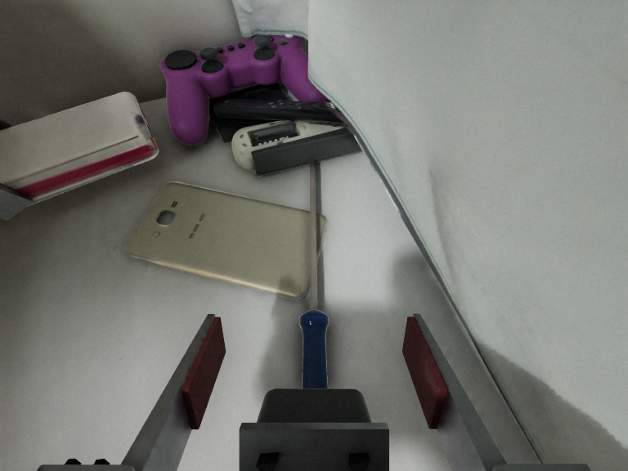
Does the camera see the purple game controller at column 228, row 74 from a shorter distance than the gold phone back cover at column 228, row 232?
No
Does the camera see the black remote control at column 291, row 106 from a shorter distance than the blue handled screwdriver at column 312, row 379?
No
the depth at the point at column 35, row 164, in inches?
8.8 inches
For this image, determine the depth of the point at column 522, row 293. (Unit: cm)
11.7 centimeters
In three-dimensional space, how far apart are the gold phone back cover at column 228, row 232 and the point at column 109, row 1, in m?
0.228 meters
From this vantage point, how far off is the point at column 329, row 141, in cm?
26.8 centimeters
